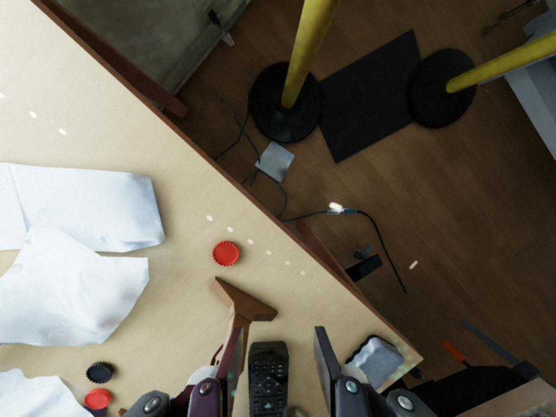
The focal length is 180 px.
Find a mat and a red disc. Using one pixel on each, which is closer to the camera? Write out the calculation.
Mat: at (348, 98), depth ≈ 87.4 cm
Red disc: at (222, 251), depth ≈ 21.5 cm
Compare the depths: 21.5 < 87.4
Answer: red disc
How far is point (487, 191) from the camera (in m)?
1.043
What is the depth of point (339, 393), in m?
0.072
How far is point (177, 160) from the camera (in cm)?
19.4
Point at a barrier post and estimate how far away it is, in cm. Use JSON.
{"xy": [279, 101], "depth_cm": 80.0}
